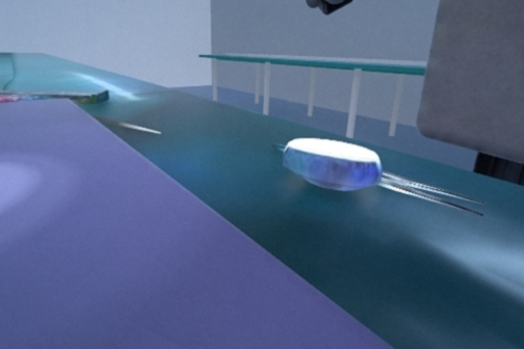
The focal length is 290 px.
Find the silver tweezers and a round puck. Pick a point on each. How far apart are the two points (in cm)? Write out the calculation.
Silver tweezers: at (393, 183), depth ≈ 17.2 cm
Round puck: at (355, 168), depth ≈ 16.0 cm
Difference across the image ≈ 2.9 cm
Depth difference = 17.2 − 16.0 = 1.2 cm
Straight-line distance = √(difference across the image² + depth difference²) = √(2.9² + 1.2²) = 3.1 cm
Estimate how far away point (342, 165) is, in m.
0.161
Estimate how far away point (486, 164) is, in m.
0.417
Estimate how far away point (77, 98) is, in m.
0.404
